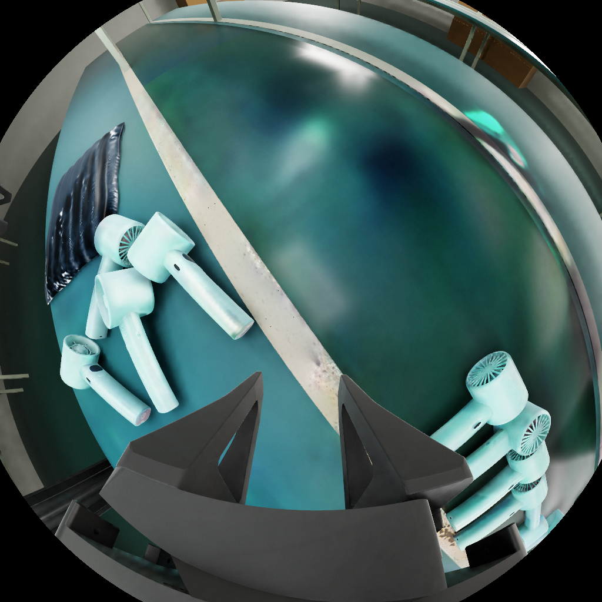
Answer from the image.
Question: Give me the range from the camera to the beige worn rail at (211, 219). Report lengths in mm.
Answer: about 230 mm

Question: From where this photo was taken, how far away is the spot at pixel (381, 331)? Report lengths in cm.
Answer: about 20.4 cm

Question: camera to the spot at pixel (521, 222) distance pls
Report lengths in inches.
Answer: about 8.0 in

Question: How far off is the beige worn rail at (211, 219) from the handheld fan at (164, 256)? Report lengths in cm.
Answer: about 7.0 cm

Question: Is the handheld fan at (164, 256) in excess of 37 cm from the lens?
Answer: nope

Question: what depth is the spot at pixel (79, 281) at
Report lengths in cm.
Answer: about 24.4 cm

